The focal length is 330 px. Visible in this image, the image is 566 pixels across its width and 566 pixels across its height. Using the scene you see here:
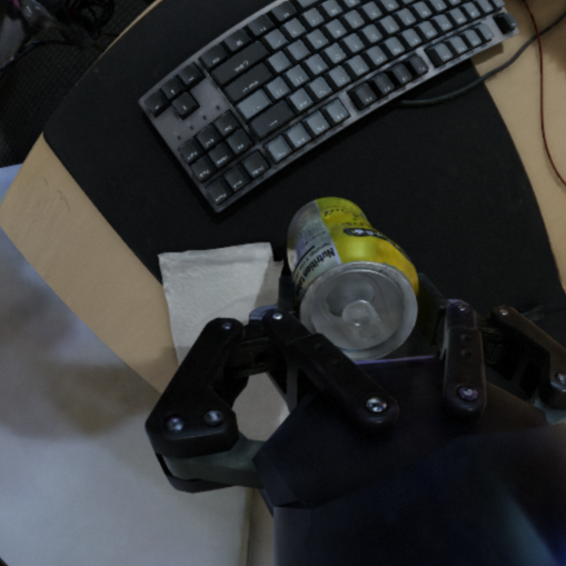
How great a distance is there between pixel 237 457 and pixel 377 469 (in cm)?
3.4

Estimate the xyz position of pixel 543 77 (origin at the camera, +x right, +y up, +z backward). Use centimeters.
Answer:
(29.4, 22.7, -24.0)

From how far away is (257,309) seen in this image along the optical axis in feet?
0.452

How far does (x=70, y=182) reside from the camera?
30.0cm

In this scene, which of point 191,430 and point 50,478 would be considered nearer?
point 191,430

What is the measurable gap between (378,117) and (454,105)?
82 mm

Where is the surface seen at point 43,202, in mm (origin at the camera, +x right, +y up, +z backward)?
(-276, 90, -308)

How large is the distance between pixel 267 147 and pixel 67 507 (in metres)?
0.684

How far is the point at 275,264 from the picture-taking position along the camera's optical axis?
1.071 feet

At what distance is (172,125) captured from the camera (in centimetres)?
25.8

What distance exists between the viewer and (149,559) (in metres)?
0.479

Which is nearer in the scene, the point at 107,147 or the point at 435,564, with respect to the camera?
the point at 435,564

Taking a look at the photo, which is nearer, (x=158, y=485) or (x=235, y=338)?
(x=235, y=338)

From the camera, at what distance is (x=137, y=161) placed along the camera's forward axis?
290 millimetres

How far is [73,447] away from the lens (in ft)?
1.742

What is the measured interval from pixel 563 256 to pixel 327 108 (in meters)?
0.361

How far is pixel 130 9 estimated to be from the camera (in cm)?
77.5
